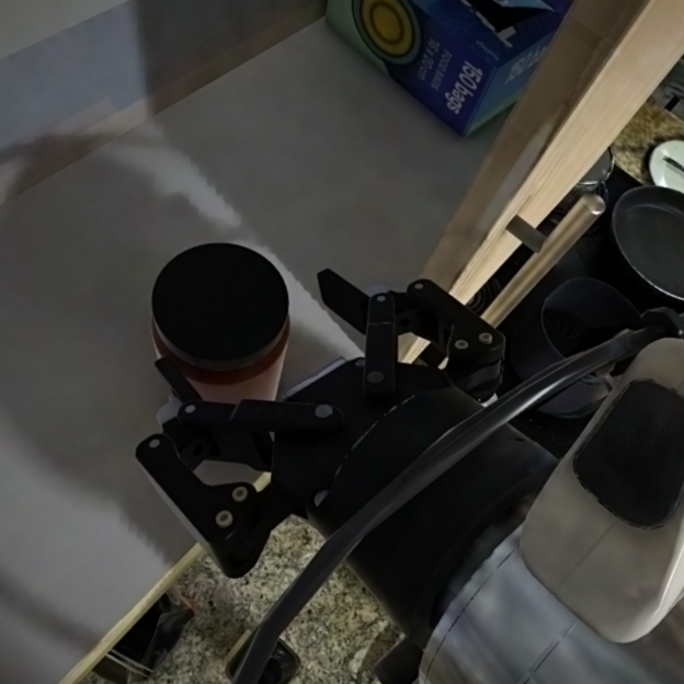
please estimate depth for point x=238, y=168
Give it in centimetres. 47.1
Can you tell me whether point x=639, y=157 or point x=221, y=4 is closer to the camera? point x=221, y=4
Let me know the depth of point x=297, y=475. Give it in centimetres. 20.4
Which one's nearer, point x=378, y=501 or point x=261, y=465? point x=378, y=501
